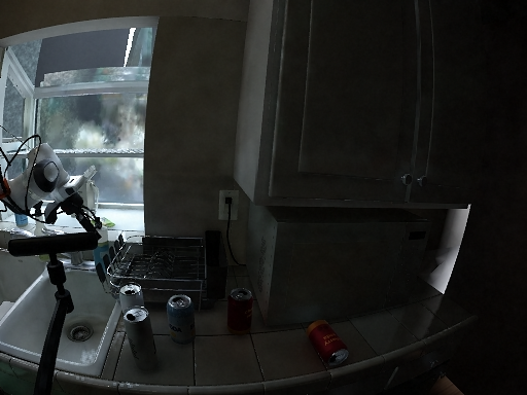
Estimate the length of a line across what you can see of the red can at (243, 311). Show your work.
True size: about 6.1 cm
Endpoints: (227, 311), (252, 312)
Size in pixels = sqrt((252 - 227)^2 + (312 - 311)^2) = 25 px
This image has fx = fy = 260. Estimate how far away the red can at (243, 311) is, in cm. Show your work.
Distance = focal length * true size / size in pixels = 260 * 6.1 / 25 = 63.4 cm
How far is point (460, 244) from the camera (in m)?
1.362
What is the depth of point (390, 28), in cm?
49.3
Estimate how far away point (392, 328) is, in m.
0.650
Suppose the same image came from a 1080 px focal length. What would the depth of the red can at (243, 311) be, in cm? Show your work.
Distance = focal length * true size / size in pixels = 1080 * 6.1 / 25 = 263.5 cm
